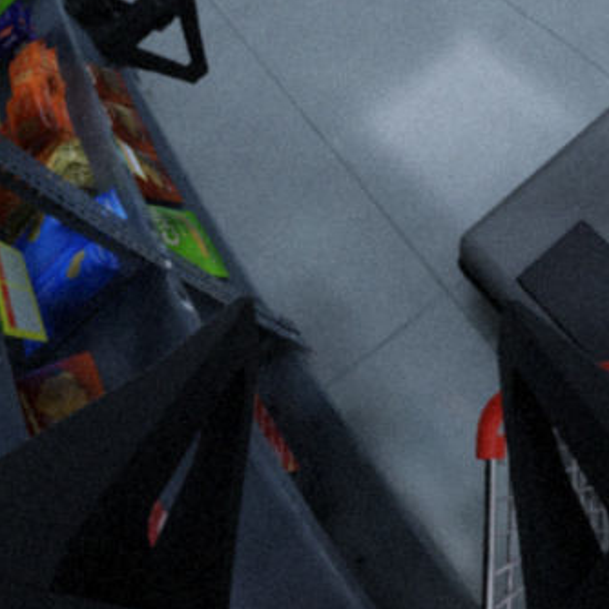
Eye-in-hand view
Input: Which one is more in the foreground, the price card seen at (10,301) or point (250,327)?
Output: Point (250,327)
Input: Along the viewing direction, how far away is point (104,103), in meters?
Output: Approx. 1.459 meters
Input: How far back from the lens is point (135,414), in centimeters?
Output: Approx. 7.2 centimeters
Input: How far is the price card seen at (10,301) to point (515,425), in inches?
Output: Approx. 16.5 inches
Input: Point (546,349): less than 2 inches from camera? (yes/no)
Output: No
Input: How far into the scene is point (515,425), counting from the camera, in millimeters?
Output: Approx. 104 millimeters
